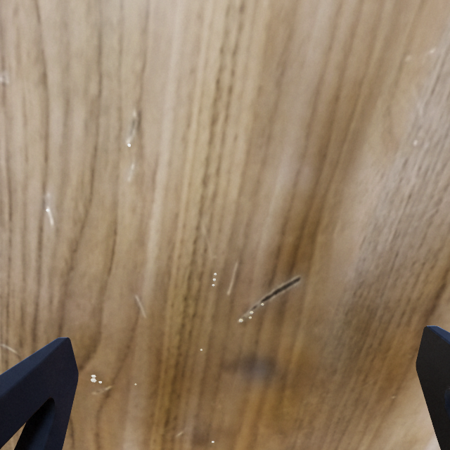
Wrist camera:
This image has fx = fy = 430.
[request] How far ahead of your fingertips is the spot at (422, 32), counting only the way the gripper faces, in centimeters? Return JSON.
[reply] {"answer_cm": 8.3}
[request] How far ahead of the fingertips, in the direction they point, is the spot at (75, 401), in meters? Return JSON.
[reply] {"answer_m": 0.084}
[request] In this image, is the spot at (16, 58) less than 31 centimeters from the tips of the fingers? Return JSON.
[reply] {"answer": true}
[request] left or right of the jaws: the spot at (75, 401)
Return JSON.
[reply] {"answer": "left"}
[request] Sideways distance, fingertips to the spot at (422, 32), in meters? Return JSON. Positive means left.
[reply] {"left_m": -0.064}
